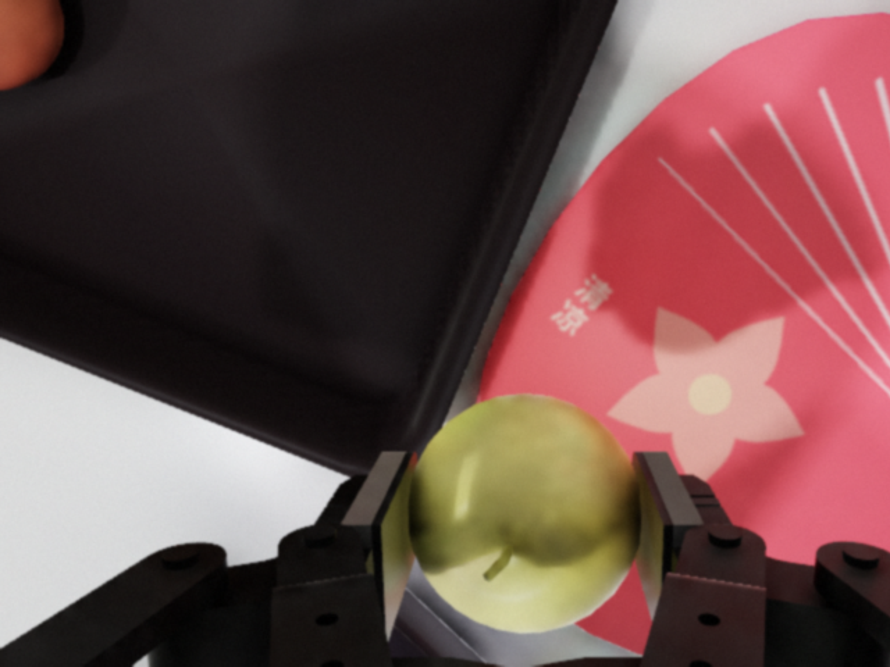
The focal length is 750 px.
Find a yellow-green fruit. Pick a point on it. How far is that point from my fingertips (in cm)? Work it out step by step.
Where the fingertips would meet: pixel (524, 504), depth ≈ 15.4 cm
Yellow-green fruit: pixel (531, 557), depth ≈ 13.7 cm
Ahead = object depth − fingertip depth = 13.7 − 15.4 = -1.7 cm
Right of the fingertips ≈ 0.1 cm
Down from the fingertips ≈ 0.6 cm
Total distance = √(ahead² + right² + down²) = √((-1.7)² + 0.1² + 0.6²) = 1.8 cm
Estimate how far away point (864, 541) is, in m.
0.26
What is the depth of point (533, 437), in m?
0.14
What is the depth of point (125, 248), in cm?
25.0
